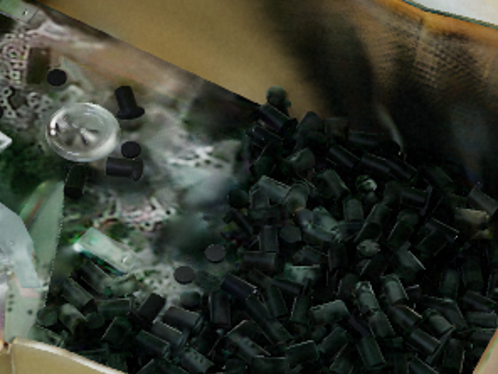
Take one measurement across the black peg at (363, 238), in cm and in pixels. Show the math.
Real size ~ 1.8 cm
Endpoints: (351, 250), (379, 225)
Size in the image = sqrt((379 - 351)**2 + (250 - 225)**2) = 38 px
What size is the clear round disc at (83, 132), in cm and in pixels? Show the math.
Real size ~ 3.5 cm
Endpoints: (45, 132), (120, 132)
Size in the image = 120 - 45 = 75 px
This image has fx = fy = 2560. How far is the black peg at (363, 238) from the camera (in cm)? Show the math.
Depth = focal length * real size / size in the image = 2560 * 1.8 / 38 = 121.3 cm
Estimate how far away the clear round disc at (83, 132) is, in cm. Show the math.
Depth = focal length * real size / size in the image = 2560 * 3.5 / 75 = 119.5 cm
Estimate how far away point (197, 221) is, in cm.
119.3
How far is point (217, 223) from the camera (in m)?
1.193
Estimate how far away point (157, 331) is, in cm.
113.5
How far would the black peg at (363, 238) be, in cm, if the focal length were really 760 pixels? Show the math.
Depth = focal length * real size / size in the image = 760 * 1.8 / 38 = 36.0 cm
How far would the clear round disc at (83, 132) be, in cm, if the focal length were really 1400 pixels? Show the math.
Depth = focal length * real size / size in the image = 1400 * 3.5 / 75 = 65.3 cm
